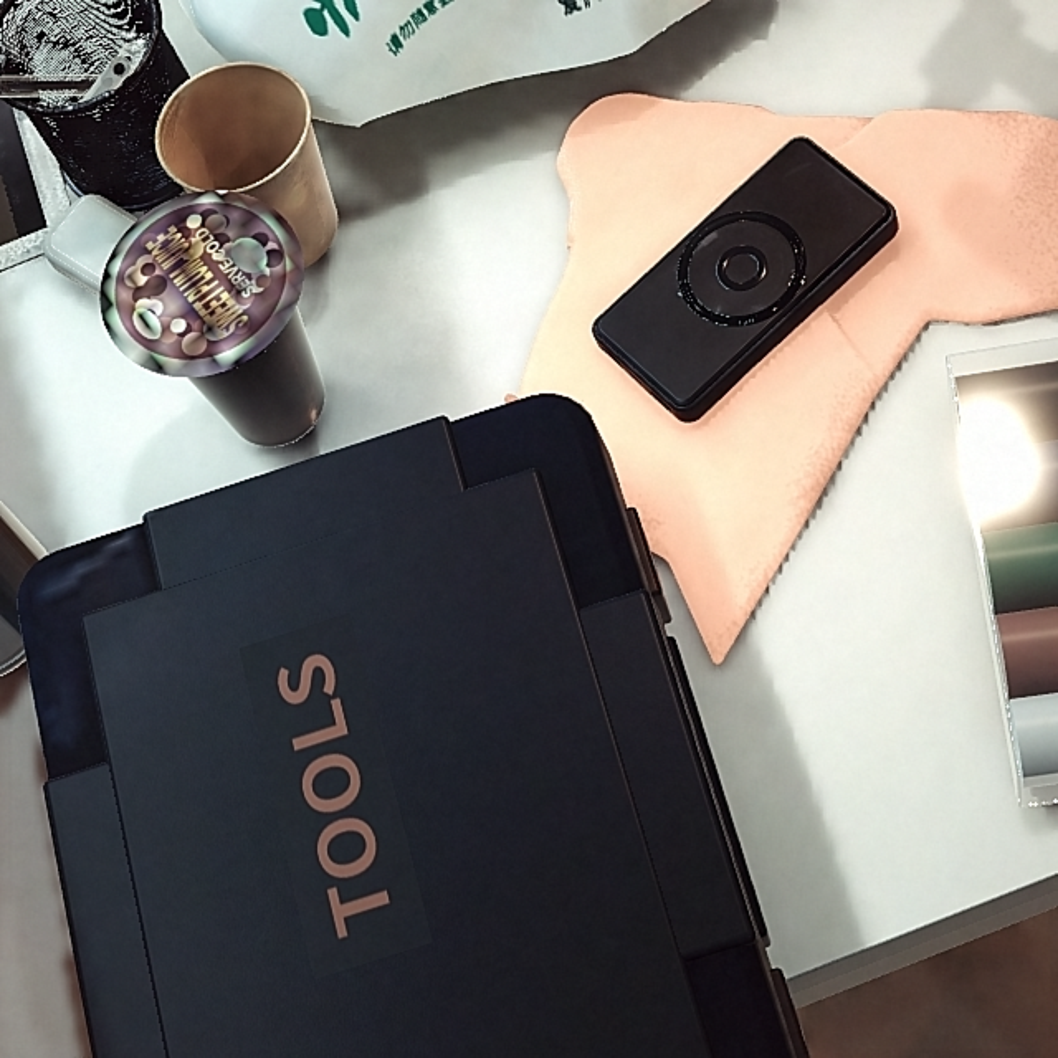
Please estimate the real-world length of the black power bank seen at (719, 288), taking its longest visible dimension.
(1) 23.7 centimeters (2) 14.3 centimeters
2
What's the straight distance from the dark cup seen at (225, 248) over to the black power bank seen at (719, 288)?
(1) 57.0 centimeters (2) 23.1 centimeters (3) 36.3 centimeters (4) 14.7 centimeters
2
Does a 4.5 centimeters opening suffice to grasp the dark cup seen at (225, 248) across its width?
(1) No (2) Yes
1
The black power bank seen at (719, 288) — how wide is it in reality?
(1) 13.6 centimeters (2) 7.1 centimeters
2
